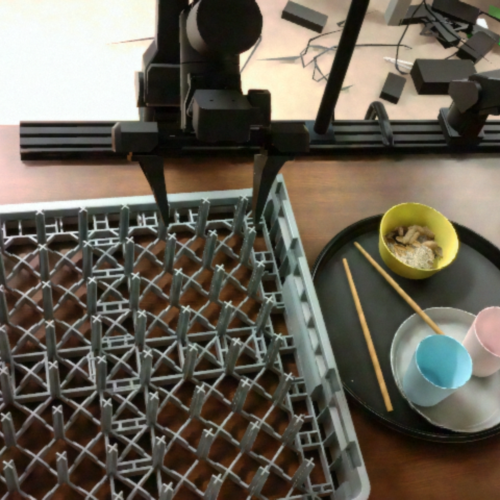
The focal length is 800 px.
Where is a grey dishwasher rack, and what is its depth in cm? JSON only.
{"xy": [306, 352], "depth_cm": 102.0}
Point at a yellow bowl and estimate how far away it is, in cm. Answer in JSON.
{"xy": [421, 213], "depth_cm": 120.8}
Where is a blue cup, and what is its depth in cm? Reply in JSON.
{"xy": [444, 355], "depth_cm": 106.0}
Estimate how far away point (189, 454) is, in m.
0.97
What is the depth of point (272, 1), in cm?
258.9
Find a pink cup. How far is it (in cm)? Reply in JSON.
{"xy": [491, 339], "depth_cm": 112.3}
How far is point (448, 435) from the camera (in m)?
1.03
